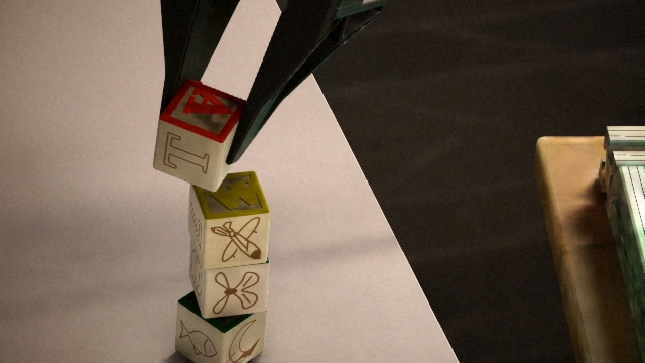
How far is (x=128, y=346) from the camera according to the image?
1.150 m

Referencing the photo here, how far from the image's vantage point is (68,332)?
115.4 centimetres

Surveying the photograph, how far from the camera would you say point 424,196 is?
9.619 ft

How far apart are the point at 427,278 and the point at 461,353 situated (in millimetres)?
125

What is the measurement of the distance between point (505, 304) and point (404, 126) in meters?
0.331

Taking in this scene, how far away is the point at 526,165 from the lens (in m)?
2.991

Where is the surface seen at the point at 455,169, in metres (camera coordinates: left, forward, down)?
(-0.158, 2.974, -0.014)

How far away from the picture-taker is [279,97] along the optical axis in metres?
1.089

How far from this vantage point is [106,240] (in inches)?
47.50

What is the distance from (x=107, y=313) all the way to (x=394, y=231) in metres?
1.721

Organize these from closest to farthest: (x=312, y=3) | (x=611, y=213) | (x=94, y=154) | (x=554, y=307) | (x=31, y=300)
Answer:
(x=312, y=3)
(x=31, y=300)
(x=94, y=154)
(x=611, y=213)
(x=554, y=307)

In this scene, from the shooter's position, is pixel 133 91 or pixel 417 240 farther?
pixel 417 240

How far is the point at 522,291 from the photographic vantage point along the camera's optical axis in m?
2.812

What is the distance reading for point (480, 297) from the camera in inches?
110.19

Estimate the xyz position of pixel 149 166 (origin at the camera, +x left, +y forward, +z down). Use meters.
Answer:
(0.087, 1.253, -0.007)

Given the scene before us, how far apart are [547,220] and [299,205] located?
20.8cm

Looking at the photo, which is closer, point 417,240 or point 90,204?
point 90,204
